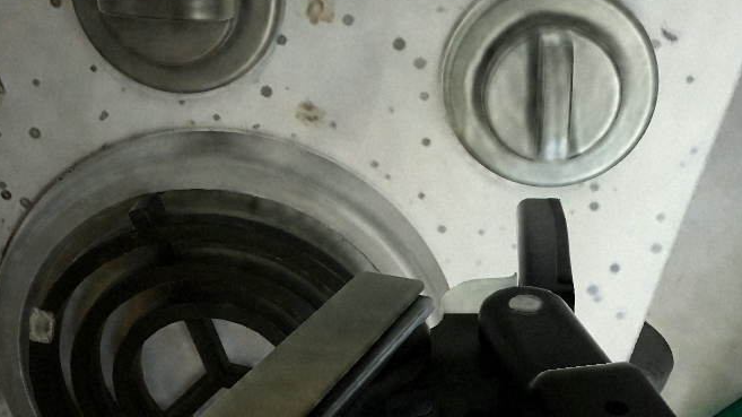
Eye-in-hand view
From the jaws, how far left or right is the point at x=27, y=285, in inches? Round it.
6 in to the left, roughly.

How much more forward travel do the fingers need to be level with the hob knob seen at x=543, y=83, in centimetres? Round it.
Estimated 6 cm.

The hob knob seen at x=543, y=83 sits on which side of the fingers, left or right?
That's left.

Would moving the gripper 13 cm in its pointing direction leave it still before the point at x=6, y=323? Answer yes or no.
No

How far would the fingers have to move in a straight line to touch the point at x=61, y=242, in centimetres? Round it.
My estimate: 16 cm.

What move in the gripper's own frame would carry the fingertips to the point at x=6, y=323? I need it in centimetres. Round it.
You'd move 16 cm to the left, 6 cm down and 6 cm forward.

